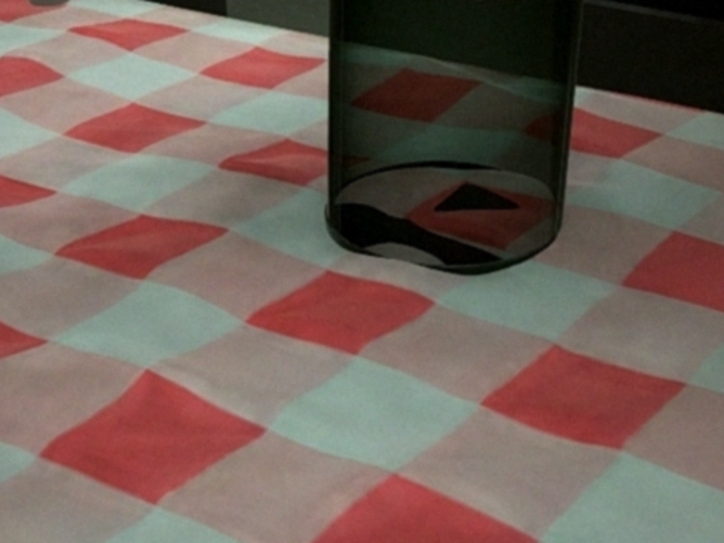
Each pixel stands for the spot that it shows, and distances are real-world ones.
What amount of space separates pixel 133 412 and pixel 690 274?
0.175 metres

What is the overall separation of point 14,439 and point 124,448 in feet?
0.102

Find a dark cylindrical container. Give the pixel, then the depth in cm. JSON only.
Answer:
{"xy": [469, 88], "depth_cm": 40.4}

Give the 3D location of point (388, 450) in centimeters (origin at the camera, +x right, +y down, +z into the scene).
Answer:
(0.7, 4.5, 34.6)

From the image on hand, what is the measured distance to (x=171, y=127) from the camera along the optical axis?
21.75 inches

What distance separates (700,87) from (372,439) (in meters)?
0.394

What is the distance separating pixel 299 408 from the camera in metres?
0.361

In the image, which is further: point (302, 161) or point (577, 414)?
point (302, 161)

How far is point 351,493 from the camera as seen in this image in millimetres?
325

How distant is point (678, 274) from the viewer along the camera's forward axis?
0.424m

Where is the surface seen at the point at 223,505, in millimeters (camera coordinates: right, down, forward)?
(-33, 55, 327)

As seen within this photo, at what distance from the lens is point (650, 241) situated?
0.442 m

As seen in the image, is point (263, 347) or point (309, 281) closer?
point (263, 347)

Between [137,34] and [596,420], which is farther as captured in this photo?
[137,34]

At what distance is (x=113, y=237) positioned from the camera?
18.16 inches

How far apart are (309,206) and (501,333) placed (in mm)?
103

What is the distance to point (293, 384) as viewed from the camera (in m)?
0.373

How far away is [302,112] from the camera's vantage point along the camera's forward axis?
560 mm
